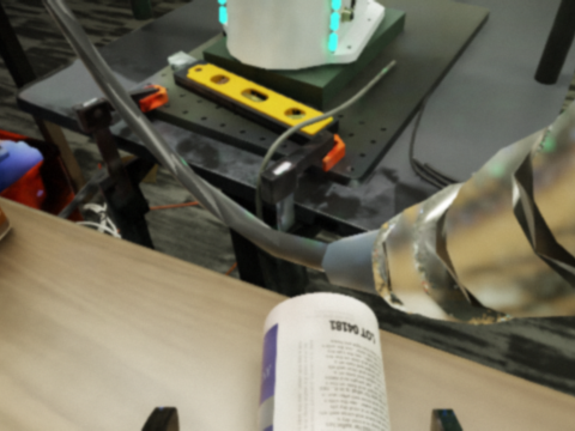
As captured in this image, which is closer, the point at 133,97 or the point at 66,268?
the point at 66,268

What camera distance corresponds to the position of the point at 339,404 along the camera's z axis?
150mm

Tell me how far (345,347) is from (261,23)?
43.1cm

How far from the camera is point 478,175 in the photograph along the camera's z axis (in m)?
0.04

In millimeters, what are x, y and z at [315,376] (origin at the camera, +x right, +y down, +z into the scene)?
(9, 52, 156)

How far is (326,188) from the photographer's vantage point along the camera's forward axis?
458mm

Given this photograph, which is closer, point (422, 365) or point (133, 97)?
point (422, 365)

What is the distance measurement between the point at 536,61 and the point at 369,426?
0.62 meters

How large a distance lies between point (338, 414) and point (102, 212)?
5.814 feet

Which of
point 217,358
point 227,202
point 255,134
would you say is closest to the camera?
point 227,202

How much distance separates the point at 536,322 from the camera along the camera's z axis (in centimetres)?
139.4

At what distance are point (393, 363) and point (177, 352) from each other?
0.10 m

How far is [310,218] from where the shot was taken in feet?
1.47

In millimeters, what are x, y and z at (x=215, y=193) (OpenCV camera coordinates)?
(-16, -5, 109)

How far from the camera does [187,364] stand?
21.4cm

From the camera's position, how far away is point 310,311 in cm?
17.4

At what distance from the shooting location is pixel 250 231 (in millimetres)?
97
